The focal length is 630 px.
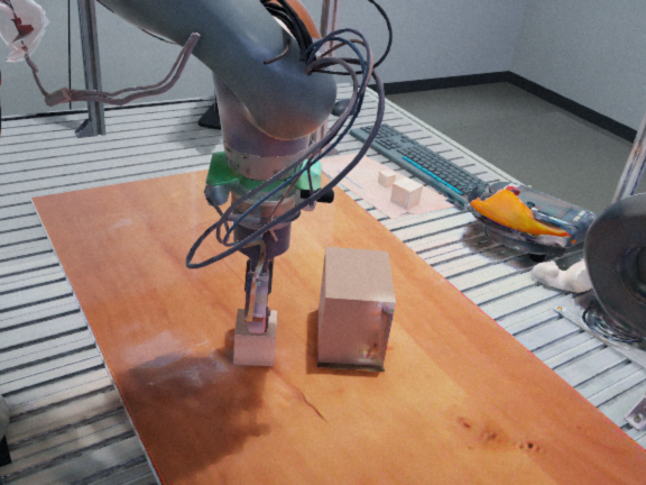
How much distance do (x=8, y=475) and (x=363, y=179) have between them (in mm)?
954

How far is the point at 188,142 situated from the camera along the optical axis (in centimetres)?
156.0

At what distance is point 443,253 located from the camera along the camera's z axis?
1253 mm

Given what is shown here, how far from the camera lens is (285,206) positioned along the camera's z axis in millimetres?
786

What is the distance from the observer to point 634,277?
1.066 m

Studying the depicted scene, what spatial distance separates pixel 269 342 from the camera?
0.915m

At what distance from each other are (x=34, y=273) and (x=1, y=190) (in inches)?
11.90

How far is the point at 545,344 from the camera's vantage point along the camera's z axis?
104.7cm

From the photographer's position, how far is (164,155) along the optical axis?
148.7 cm

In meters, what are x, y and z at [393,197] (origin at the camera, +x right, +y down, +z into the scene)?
(0.155, -0.100, 1.389)

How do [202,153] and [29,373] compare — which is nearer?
[29,373]

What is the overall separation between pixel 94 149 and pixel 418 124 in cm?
88.8

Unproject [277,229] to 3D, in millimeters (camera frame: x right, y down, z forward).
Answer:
(-57, -16, 802)

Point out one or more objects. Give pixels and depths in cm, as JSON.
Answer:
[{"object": "carton", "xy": [348, 310], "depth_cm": 90.0}]

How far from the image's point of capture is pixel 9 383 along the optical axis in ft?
2.887

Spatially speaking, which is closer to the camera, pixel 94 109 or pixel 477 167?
pixel 94 109

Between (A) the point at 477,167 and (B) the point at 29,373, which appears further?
(A) the point at 477,167

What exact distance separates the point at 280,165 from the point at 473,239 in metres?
0.681
